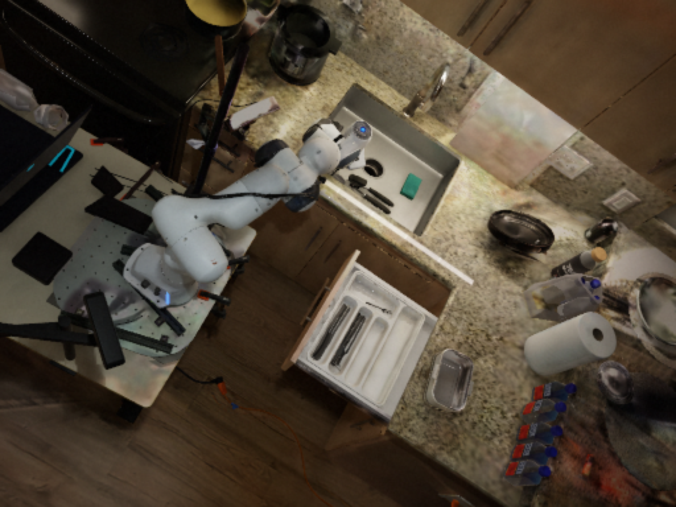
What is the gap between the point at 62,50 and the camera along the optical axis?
6.727ft

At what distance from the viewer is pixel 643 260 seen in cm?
230.8

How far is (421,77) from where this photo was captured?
225.7cm

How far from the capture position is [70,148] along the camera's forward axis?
6.297ft

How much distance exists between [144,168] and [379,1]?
3.277 feet

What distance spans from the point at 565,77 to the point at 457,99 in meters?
0.652

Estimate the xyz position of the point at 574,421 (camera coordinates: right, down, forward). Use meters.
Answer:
(0.762, 0.541, 1.920)

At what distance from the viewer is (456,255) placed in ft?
7.085

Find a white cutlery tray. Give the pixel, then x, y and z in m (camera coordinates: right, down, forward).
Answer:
[363,370], at (0.085, 0.385, 1.969)

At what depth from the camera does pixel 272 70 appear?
2198 mm

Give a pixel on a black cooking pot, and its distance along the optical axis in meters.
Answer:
(300,28), 2.206 meters

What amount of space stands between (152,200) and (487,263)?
1.205 metres

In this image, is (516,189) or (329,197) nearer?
(329,197)

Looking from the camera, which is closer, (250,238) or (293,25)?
(250,238)

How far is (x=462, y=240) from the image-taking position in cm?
219.5

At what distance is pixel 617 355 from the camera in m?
2.083

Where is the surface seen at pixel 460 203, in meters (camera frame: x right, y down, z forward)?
(0.462, -0.187, 2.258)

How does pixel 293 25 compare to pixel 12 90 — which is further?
pixel 293 25

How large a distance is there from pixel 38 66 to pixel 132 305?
3.452 feet
